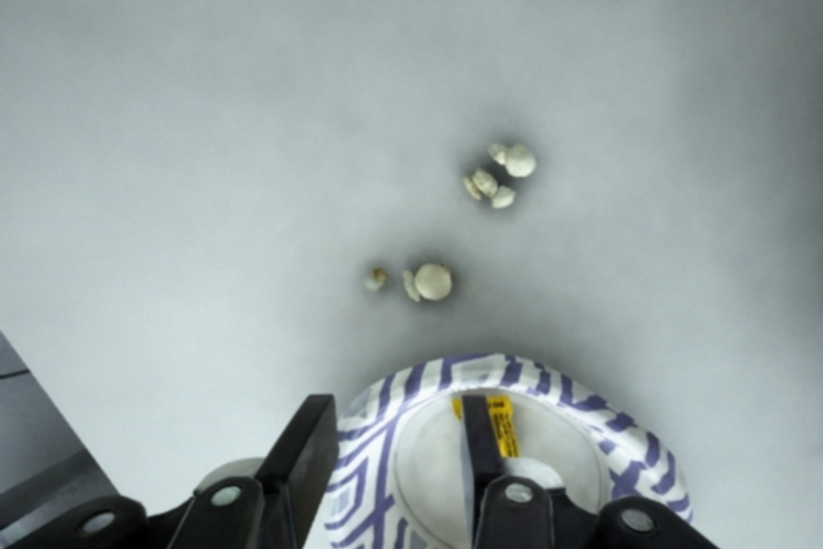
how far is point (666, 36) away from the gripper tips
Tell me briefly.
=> About 0.154 m.
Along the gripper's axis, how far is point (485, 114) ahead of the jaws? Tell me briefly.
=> Point (485, 114): 0.065 m.
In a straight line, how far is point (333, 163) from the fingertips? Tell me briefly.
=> Roughly 0.114 m.
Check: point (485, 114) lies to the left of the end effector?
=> nope
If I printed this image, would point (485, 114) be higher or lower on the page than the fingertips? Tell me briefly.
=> In the image, point (485, 114) appears higher than the fingertips.
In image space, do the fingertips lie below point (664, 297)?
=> Yep.
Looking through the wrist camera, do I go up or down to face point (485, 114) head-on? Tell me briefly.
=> Up, in the camera frame.
